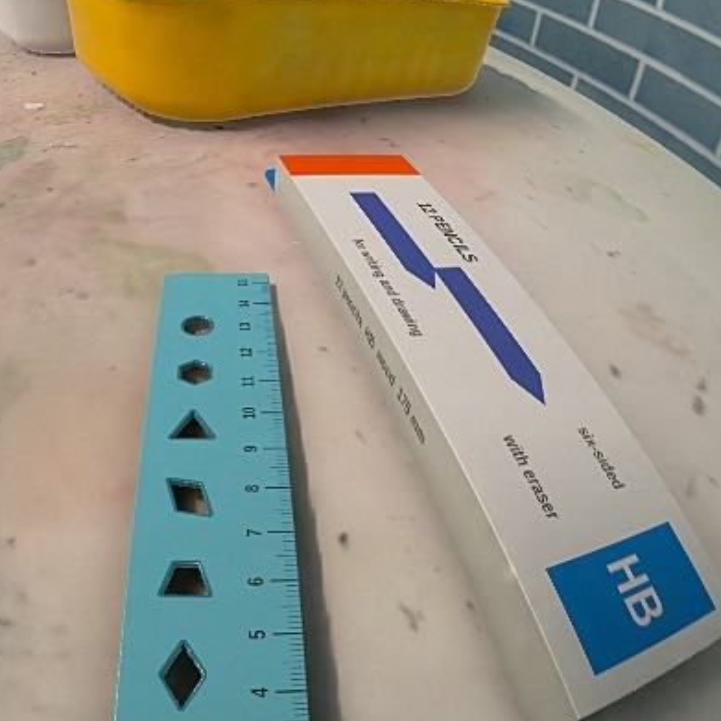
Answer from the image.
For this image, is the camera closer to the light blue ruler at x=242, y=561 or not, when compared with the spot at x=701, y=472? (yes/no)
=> yes
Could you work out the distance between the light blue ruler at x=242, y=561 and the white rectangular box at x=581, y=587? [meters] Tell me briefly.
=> It's about 0.061 m.
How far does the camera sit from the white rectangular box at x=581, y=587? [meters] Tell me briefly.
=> About 0.098 m from the camera.
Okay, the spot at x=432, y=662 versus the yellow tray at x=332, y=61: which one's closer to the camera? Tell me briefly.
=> The spot at x=432, y=662 is nearer.
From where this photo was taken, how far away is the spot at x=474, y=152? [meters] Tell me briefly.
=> 0.276 m.
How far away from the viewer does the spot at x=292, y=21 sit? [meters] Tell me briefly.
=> It's about 0.222 m away.
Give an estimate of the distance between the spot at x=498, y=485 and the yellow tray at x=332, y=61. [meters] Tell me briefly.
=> Somewhere around 0.216 m.
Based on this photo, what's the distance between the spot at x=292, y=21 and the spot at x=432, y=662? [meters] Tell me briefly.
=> 0.233 m or so.
